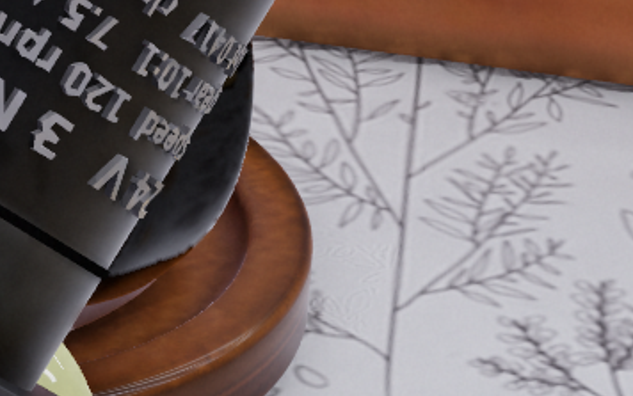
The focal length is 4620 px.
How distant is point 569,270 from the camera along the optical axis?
0.707 metres

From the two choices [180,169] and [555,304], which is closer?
[180,169]

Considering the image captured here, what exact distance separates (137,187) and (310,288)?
35.7cm

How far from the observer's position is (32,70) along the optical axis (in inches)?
12.89

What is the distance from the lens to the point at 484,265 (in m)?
0.707

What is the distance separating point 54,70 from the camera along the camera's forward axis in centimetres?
32.8

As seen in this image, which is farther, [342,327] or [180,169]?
[342,327]

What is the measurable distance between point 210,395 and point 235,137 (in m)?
0.063

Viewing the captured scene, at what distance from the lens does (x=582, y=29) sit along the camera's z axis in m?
0.754

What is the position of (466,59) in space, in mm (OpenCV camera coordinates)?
(25, -23, 760)

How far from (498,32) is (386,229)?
0.186 feet

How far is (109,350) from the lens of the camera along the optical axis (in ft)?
2.166

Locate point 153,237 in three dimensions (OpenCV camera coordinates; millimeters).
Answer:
(-22, 5, 611)

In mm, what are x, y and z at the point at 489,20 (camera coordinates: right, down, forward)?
(28, -29, 756)

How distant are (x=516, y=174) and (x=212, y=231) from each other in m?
0.063

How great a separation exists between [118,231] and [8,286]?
0.53 inches

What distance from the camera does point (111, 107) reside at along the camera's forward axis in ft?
1.092

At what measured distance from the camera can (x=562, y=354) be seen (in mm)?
686

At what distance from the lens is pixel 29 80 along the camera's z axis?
32.8 centimetres
